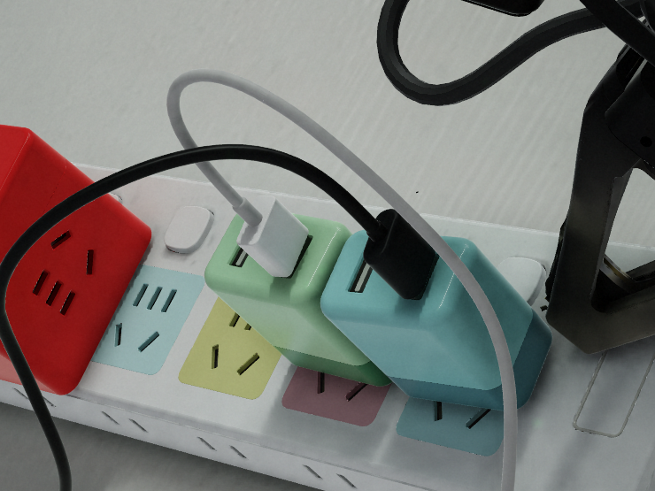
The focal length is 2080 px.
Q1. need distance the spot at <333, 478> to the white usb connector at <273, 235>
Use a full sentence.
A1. The segment joining the spot at <333, 478> and the white usb connector at <273, 235> has a length of 8.2 centimetres.

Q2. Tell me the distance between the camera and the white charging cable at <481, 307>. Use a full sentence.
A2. In camera coordinates, the white charging cable at <481, 307> has a depth of 47.8 centimetres.

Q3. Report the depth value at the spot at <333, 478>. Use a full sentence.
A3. The photo places the spot at <333, 478> at a depth of 56.6 centimetres.

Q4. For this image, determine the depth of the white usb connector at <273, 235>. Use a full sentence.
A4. The white usb connector at <273, 235> sits 52.0 centimetres from the camera.

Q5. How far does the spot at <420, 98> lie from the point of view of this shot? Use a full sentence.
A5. From the viewpoint of this photo, the spot at <420, 98> is 44.6 centimetres away.

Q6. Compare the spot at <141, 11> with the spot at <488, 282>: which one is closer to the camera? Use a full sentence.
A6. In this photo, of the spot at <141, 11> and the spot at <488, 282>, the one closer to the camera is the spot at <488, 282>.

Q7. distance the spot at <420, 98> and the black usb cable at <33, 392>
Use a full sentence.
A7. Between the spot at <420, 98> and the black usb cable at <33, 392>, the distance is 15.1 centimetres.

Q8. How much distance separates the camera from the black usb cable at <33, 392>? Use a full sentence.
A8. The estimated depth of the black usb cable at <33, 392> from the camera is 53.9 centimetres.

